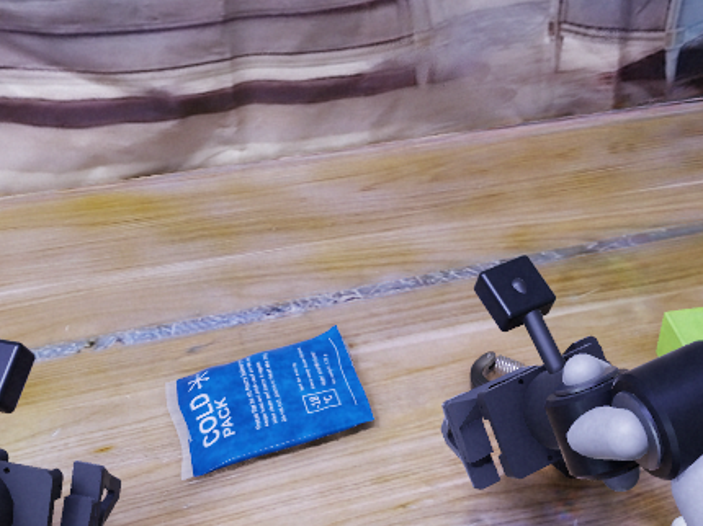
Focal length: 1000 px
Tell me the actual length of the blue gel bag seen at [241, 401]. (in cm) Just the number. 16.3
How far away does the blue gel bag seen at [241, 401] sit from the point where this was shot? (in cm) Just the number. 87.3
